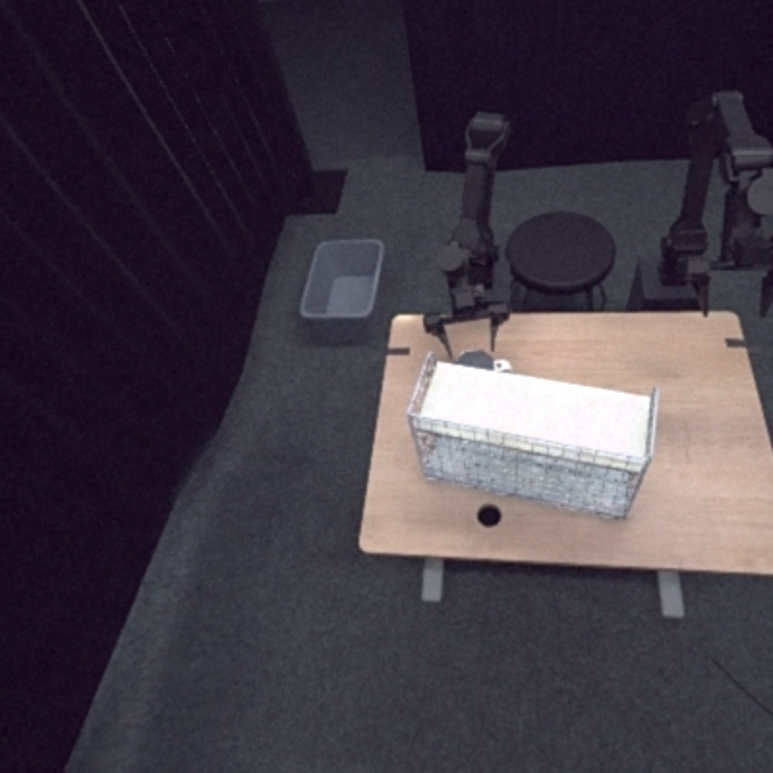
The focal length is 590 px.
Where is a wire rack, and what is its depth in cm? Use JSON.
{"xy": [538, 416], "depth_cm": 103.7}
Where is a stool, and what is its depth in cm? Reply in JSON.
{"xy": [582, 248], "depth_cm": 183.9}
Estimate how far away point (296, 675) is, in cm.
166.7
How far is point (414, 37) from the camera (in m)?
2.309
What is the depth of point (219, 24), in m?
2.067
